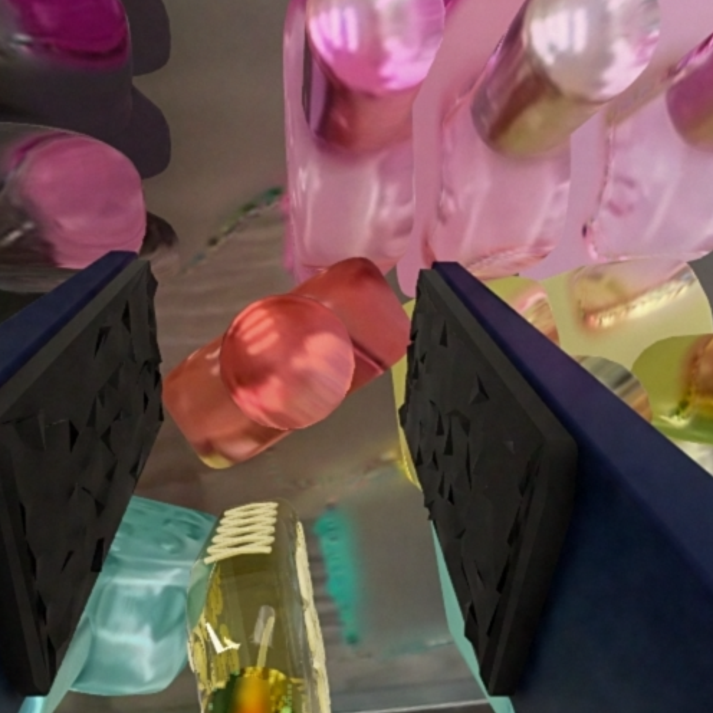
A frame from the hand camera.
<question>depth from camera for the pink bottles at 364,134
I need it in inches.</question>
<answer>4.6 inches from the camera.</answer>
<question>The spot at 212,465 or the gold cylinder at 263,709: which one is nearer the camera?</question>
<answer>The gold cylinder at 263,709.</answer>
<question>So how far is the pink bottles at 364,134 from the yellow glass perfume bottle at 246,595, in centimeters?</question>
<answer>Somewhere around 9.7 centimeters.</answer>
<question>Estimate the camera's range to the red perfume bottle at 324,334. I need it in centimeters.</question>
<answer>Roughly 9.4 centimeters from the viewpoint.</answer>
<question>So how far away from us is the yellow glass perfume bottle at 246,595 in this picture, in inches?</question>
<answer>5.1 inches from the camera.</answer>
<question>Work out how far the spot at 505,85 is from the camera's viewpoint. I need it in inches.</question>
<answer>Looks like 4.4 inches.</answer>
